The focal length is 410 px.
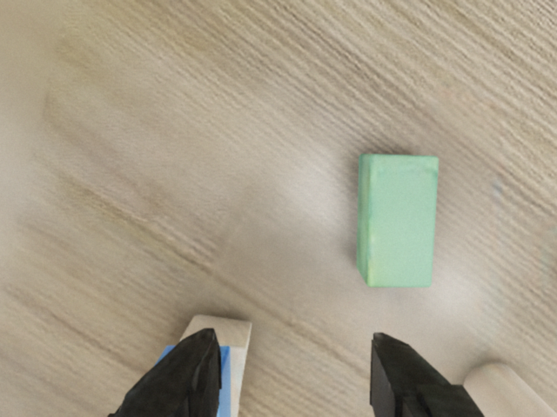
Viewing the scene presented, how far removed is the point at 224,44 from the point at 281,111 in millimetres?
41

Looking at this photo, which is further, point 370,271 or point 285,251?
point 285,251

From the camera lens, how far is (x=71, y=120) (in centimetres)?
20.2

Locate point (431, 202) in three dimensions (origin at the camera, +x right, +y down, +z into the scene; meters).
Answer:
(0.065, -0.002, 0.173)

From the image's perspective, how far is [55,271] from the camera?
213mm

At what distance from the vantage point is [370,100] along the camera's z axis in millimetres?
197

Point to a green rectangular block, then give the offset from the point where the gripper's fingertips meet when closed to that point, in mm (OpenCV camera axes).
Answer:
[410,182], offset (50, -64, 33)

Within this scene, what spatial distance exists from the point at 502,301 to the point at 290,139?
0.137 m

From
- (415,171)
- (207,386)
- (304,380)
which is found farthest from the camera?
(304,380)

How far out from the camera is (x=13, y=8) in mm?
196

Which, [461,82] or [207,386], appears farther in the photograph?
[461,82]

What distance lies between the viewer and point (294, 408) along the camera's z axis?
0.721 ft

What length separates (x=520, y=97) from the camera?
0.195 m

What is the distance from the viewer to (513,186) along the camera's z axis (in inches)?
7.89

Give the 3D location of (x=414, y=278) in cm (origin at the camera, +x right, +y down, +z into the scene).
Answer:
(5.9, 3.0, 17.8)

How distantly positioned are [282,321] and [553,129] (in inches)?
6.47

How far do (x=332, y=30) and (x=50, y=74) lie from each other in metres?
0.134

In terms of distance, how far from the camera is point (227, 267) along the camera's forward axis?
8.27 inches
